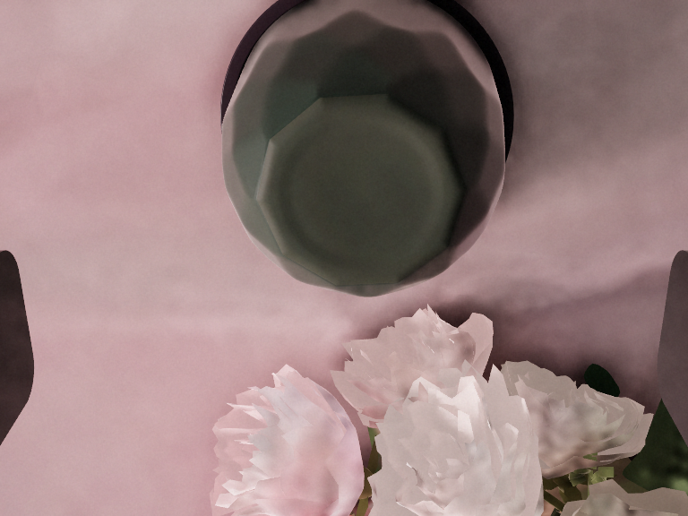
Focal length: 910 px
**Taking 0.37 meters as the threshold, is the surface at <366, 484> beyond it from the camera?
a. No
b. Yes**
a

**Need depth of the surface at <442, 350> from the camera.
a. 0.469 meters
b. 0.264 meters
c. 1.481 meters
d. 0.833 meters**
b

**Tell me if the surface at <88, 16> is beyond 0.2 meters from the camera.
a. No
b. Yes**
b

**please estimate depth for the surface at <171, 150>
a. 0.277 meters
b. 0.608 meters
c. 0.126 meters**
a

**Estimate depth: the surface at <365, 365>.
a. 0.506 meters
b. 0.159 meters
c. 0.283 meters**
c

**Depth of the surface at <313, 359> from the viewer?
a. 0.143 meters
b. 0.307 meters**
b

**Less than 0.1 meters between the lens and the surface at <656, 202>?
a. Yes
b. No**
b

